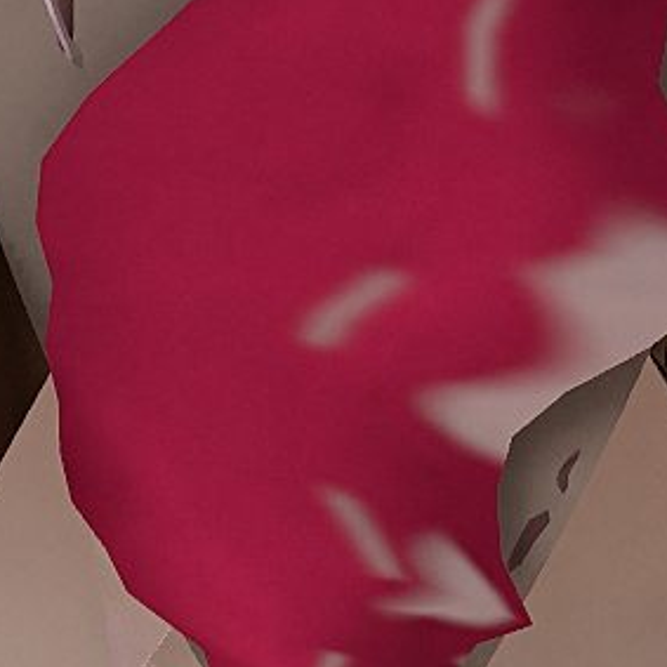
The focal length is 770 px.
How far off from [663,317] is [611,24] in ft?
0.07

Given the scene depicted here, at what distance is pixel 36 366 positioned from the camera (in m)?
0.08

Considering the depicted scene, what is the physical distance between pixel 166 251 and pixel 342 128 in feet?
0.06

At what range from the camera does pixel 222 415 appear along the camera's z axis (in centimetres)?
6.7

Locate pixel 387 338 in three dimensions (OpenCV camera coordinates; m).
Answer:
(0.005, 0.000, 0.064)

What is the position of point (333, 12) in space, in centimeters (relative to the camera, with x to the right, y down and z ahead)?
(0.0, -2.2, 5.0)

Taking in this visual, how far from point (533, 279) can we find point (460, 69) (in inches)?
0.65

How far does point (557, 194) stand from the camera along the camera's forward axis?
5.1 cm

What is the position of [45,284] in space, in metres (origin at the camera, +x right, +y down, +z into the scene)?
(-0.028, -0.004, 0.072)

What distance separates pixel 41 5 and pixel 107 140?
0.051ft

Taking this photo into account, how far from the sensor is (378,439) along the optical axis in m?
0.07

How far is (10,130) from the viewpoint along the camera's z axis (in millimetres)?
64

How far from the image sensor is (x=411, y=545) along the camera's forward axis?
0.247ft

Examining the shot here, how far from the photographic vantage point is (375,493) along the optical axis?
0.07m

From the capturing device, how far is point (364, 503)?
0.242 feet

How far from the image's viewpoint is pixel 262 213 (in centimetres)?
5.7

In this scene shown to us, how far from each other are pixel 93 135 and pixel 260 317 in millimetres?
20

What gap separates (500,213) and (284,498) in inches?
1.37
